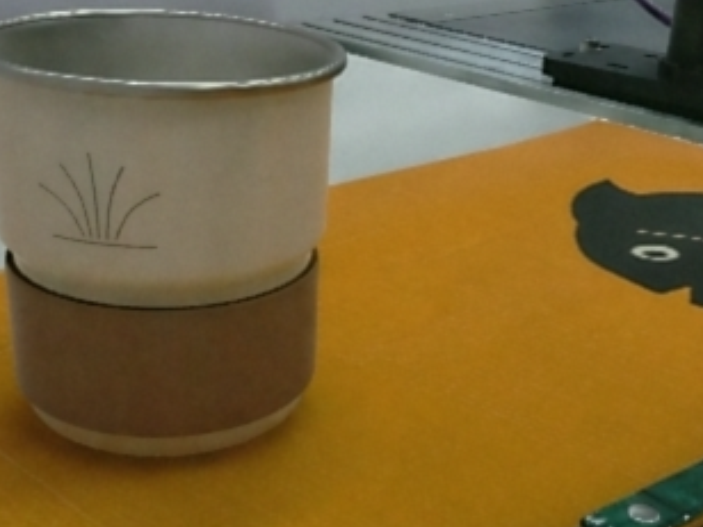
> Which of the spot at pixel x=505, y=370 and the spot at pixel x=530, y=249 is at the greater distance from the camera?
The spot at pixel x=530, y=249
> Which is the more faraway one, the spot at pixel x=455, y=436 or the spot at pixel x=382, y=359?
The spot at pixel x=382, y=359
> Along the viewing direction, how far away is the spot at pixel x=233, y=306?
~223mm
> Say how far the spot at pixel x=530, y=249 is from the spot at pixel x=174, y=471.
~173mm
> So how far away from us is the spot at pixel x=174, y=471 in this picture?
~232mm
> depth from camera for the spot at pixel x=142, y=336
~219mm
